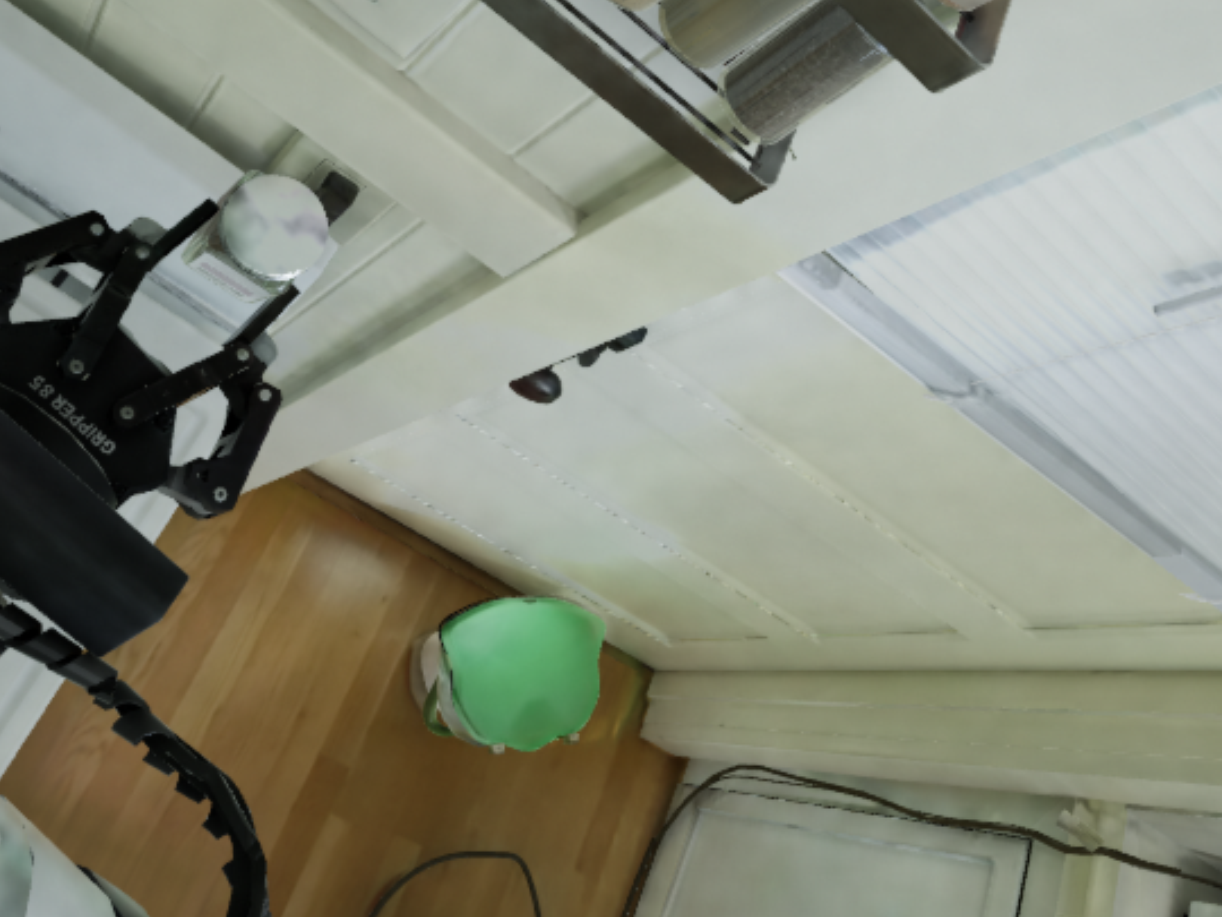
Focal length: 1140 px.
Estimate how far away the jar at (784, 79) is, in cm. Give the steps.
Physical span ~ 7.3 cm
Edges: (729, 118), (859, 28)
Span in the image = sqrt((859 - 729)**2 + (118 - 28)**2) = 158 px
Depth = focal length * physical span / span in the image = 1140 * 7.3 / 158 = 52.7 cm
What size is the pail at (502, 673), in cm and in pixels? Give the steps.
Physical span ~ 29.1 cm
Edges: (423, 677), (597, 670)
Span in the image = sqrt((597 - 423)**2 + (677 - 670)**2) = 174 px
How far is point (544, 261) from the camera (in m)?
0.78
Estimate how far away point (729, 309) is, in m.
1.01
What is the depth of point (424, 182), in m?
0.76
